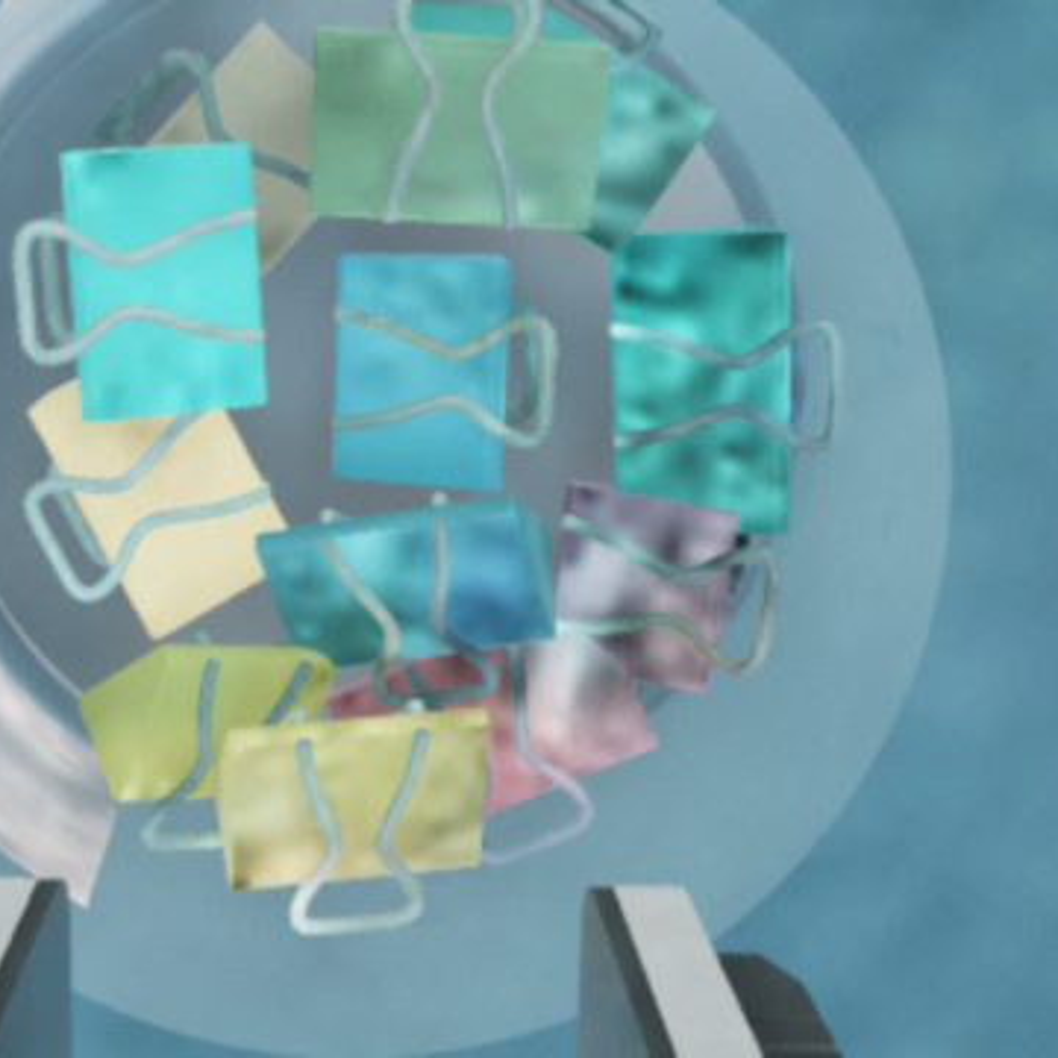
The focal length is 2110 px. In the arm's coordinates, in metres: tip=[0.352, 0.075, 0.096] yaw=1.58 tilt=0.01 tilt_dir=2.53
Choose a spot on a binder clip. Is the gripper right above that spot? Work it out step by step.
Binder clip: at (377, 771)
Spot straight below the gripper: (332, 771)
Error right in the picture ≈ 0.005 m
Error up in the picture ≈ 0.000 m
Picture right, in the arm's axes = (cos(yaw), sin(yaw)) = (cos(1.58), sin(1.58)) = (-0.009, 1.000)
Picture up, in the arm's axes = (-sin(yaw), cos(yaw)) = (-1.000, -0.009)
Move = error right × picture right + error up × picture up = 0.005 × (-0.009, 1.000) + 0.000 × (-1.000, -0.009) = (0.000, 0.005) m
New position = tip + move = (0.352, 0.075) + (0.000, 0.005) = (0.352, 0.080) m
Distance to move = √(0.000² + 0.005²) = 0.005 m
Lined up (within 0.02 m)? 0.005 < 0.02, so yes
